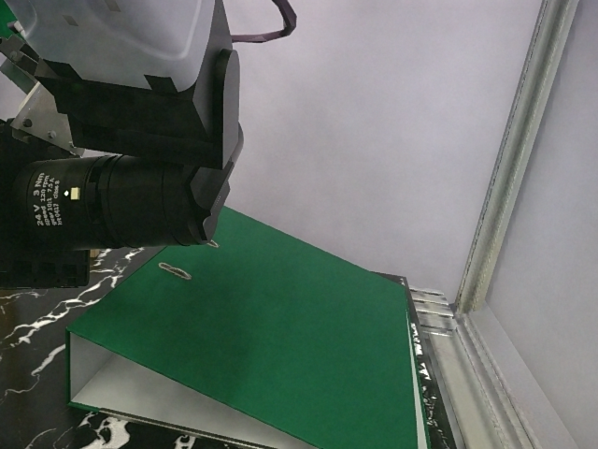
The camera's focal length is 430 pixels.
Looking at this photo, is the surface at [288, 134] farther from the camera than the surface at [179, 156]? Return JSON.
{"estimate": true}
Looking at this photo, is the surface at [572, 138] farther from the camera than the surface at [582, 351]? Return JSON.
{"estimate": true}
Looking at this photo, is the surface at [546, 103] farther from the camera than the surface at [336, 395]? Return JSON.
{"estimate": true}
